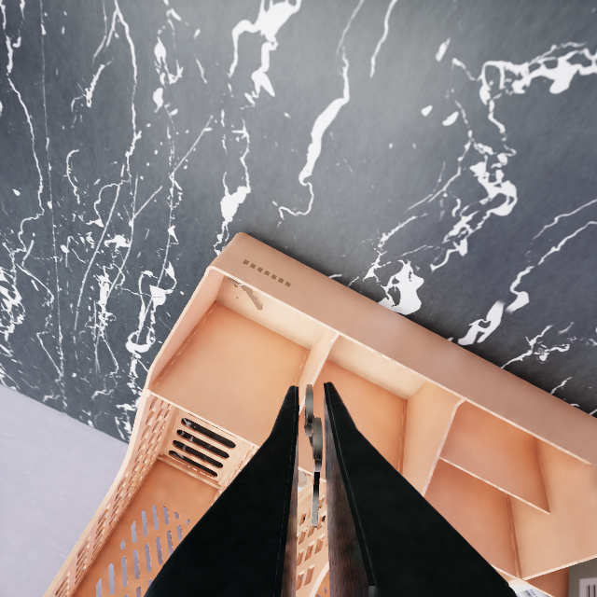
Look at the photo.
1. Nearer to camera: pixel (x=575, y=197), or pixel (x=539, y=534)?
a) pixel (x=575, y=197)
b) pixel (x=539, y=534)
a)
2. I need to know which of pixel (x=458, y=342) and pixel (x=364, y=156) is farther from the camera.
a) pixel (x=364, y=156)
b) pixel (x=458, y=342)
b)
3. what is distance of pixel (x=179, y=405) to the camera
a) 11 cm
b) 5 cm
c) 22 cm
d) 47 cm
c)
